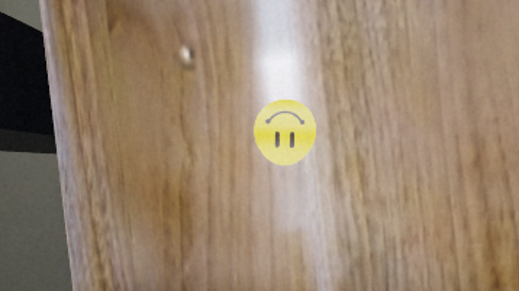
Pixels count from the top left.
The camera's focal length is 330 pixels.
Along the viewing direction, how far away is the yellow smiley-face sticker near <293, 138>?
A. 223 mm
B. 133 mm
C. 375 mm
B. 133 mm
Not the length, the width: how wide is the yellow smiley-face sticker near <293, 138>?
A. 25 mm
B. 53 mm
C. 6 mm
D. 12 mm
A. 25 mm
